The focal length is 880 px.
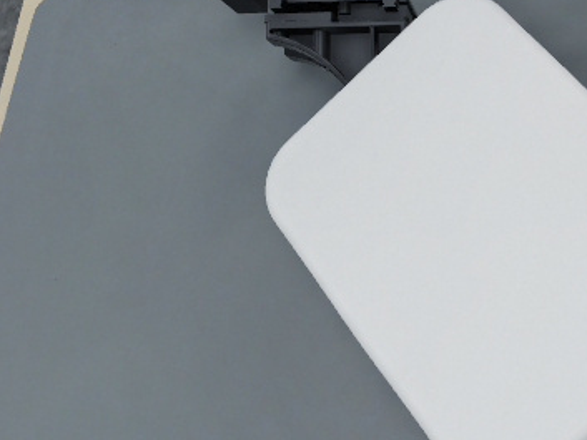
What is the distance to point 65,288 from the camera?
788 mm

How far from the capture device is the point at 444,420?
1.557ft

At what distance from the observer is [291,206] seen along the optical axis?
0.567 m

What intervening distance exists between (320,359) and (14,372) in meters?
0.297

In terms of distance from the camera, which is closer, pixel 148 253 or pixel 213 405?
pixel 213 405

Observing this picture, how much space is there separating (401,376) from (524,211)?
0.381 feet

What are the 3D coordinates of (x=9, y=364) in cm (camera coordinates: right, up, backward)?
(-24.7, -12.7, -78.8)

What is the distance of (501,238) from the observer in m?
0.492

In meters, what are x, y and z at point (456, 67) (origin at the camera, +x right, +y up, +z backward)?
(0.099, 0.092, -0.540)

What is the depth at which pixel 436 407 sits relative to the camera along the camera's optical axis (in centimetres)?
47.9

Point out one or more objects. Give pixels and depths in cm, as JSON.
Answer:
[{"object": "white box", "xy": [471, 229], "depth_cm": 50.2}]

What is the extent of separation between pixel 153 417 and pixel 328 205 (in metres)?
0.253

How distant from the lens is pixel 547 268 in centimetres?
47.3

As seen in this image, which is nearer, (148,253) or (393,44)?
(393,44)

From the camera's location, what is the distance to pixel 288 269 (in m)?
0.683

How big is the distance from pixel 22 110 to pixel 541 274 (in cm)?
59.7

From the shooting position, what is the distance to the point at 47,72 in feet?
2.958
